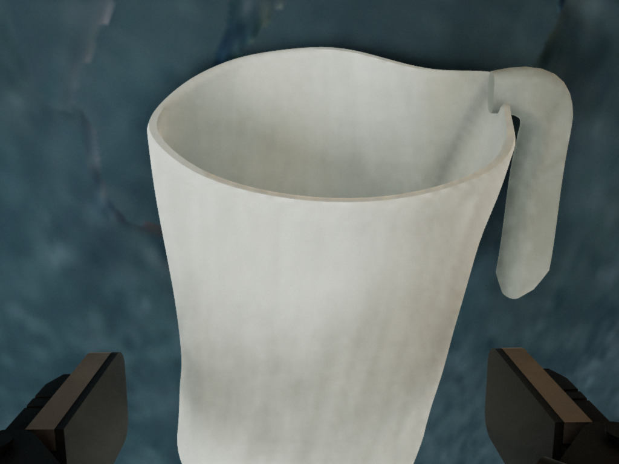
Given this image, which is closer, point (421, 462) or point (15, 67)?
point (15, 67)

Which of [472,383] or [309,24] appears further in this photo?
[472,383]

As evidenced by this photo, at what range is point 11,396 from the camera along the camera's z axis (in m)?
0.192

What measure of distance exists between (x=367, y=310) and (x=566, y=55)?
123mm

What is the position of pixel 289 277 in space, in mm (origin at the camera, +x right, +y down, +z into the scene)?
(-4, 8, 113)

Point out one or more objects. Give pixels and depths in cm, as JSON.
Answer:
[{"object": "pitcher", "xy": [377, 209], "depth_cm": 10.3}]

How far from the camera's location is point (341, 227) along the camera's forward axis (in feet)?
0.343

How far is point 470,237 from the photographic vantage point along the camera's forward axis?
12.2 centimetres

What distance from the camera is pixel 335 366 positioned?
0.123 metres

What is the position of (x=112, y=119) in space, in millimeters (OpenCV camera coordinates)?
(-52, -30, 164)

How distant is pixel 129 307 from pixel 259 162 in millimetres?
61

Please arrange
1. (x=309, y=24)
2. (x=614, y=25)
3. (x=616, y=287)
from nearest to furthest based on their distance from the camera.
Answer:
1. (x=309, y=24)
2. (x=614, y=25)
3. (x=616, y=287)

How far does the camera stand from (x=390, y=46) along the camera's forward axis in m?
0.175

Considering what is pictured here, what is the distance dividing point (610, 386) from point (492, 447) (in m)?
0.058

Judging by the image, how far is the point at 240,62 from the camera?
16.0 centimetres

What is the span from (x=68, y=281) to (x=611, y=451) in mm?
145

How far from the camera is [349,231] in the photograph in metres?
0.105

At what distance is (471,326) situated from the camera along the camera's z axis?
230 millimetres
